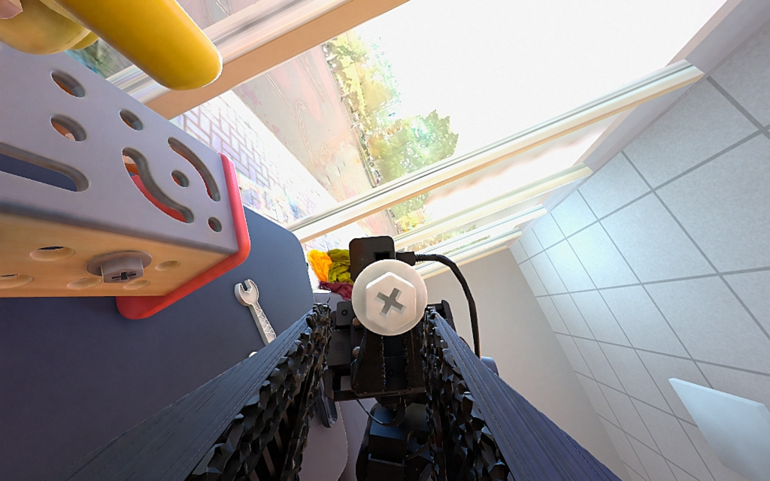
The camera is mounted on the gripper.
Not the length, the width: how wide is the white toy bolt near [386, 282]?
It's about 3.3 cm across.
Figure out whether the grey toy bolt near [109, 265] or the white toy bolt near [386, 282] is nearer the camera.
It looks like the white toy bolt is nearer.
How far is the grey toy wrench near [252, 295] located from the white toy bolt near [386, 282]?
About 45.6 cm apart.
